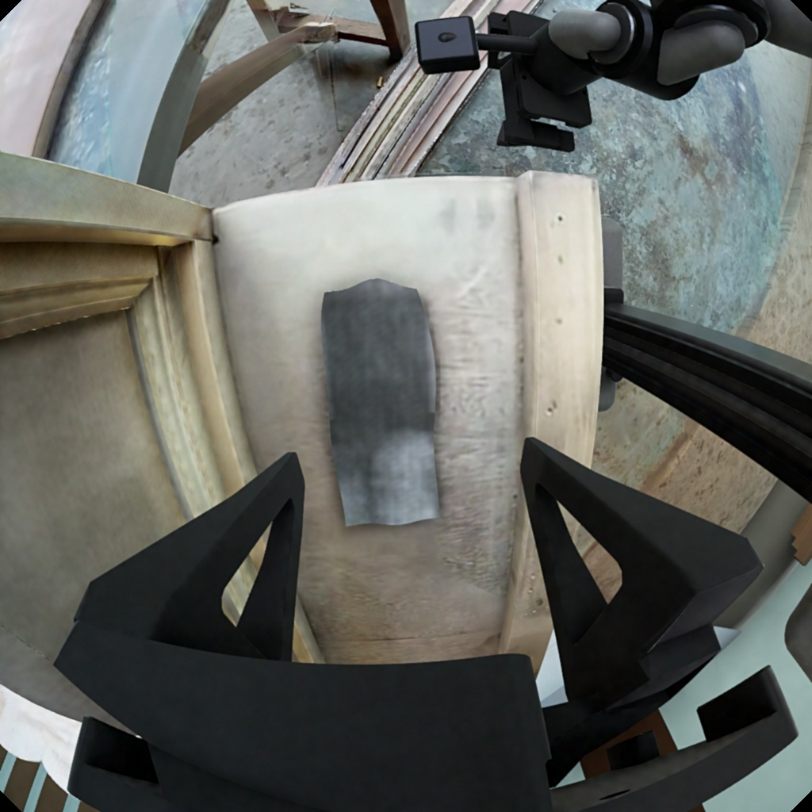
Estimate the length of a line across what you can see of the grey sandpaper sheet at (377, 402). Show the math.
Physical size ≈ 4.6 cm
Opposite edges: (328, 407), (435, 397)
Size in pixels = √((435 − 328)² + (407 − 397)²) = 107 px
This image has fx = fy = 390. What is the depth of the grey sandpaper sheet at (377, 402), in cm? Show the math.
Distance = focal length × physical size / size in pixels = 390 × 4.6 / 107 = 16.8 cm
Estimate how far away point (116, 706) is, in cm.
3.1
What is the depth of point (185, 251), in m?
0.127
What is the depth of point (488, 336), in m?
0.163
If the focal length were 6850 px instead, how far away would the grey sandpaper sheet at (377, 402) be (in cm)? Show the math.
Distance = focal length × physical size / size in pixels = 6850 × 4.6 / 107 = 294.5 cm
